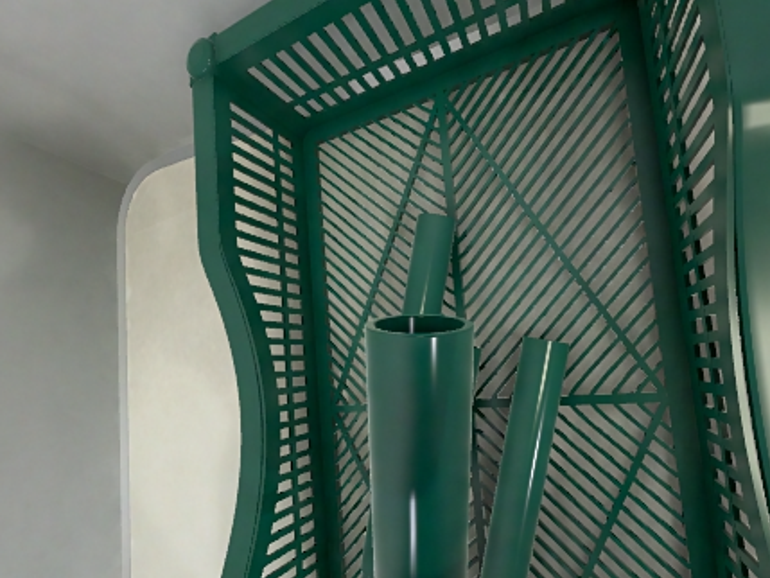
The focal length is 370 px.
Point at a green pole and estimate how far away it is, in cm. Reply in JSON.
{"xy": [415, 383], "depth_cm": 6.2}
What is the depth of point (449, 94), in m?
0.207
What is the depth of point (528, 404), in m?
0.160
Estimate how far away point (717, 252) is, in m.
0.122
